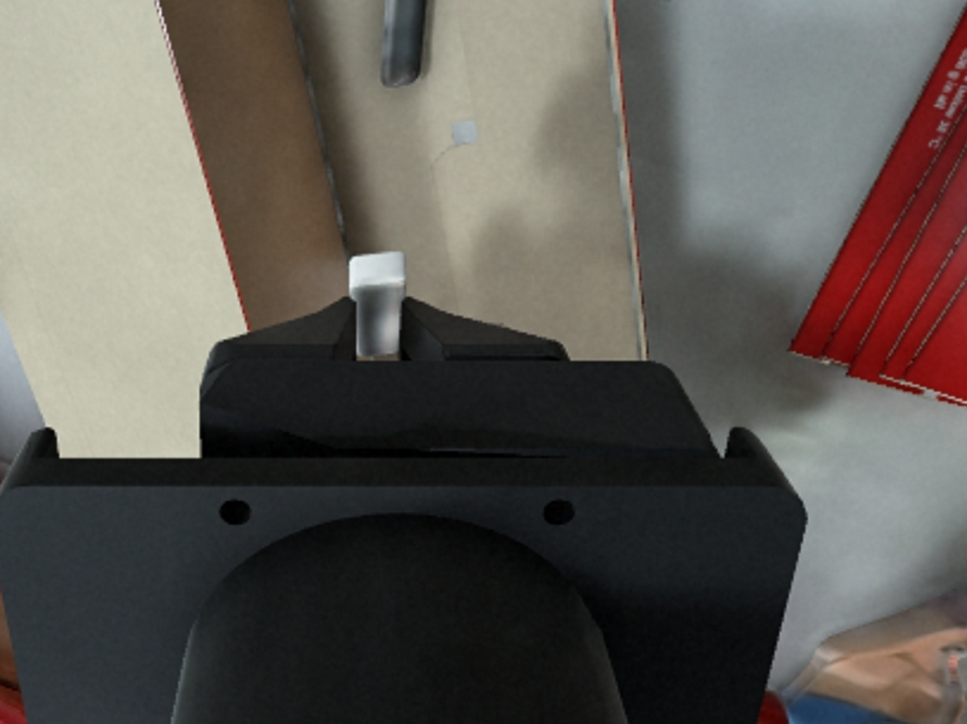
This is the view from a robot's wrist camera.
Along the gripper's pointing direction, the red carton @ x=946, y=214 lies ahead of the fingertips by six centimetres.
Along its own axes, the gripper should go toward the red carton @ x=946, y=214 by seventeen centimetres right and zero centimetres up.
